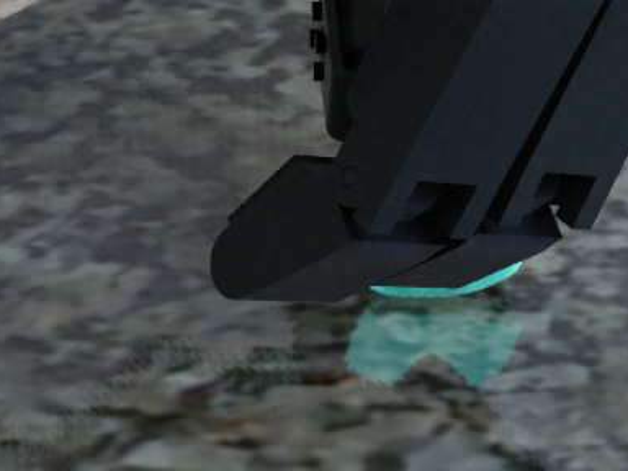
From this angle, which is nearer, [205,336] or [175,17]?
[205,336]

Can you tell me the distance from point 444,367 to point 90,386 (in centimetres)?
6.3

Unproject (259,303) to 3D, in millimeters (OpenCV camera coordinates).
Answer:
(-10, 12, 580)

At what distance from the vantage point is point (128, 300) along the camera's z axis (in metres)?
0.580

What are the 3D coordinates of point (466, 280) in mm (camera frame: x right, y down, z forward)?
(27, 8, 564)

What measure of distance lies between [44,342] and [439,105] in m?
0.101

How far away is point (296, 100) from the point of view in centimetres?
65.2

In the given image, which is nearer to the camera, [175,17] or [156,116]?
[156,116]

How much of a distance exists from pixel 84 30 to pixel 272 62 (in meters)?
0.043

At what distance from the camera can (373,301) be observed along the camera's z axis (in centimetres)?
58.1

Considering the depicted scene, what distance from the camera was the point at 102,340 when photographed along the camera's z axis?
567 millimetres

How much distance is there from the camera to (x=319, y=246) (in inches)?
20.51

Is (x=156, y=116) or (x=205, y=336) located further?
(x=156, y=116)

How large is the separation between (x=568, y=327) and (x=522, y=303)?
0.46 inches

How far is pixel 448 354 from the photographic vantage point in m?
0.565

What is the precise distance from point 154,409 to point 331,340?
39mm

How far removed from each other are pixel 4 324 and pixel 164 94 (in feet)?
0.319

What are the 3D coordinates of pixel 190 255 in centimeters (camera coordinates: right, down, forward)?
(-2.3, 0.4, 59.5)

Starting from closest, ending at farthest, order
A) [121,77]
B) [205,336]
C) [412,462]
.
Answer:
[412,462]
[205,336]
[121,77]

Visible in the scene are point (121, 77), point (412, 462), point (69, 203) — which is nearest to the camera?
point (412, 462)

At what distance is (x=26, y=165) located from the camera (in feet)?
2.050

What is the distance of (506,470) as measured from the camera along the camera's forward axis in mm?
533

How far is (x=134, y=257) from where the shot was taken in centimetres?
59.4
